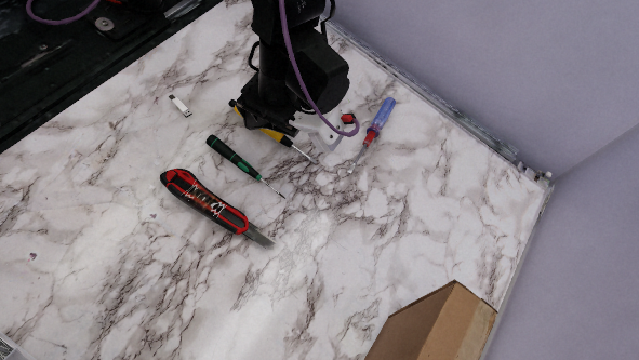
Tell me the distance from the viewpoint to the spot at (250, 260). Use mm. Tell me briefly.
Answer: Close to 695 millimetres.
How far is the yellow screwdriver located at (278, 136) from the spot at (41, 348), in mm? Tell me briefly.
Answer: Close to 430 millimetres.
Depth difference? the spot at (373, 110) vs. the yellow screwdriver located at (278, 136). Use mm. Answer in a sentence.
Answer: The gap is 119 millimetres.
From this vantage point, how far off is the spot at (535, 293), in mm? Tell me briefly.
Answer: Close to 738 millimetres.
Along the viewing direction, how far away is the spot at (354, 125), in mm? Tell me briefly.
Answer: 873 millimetres.
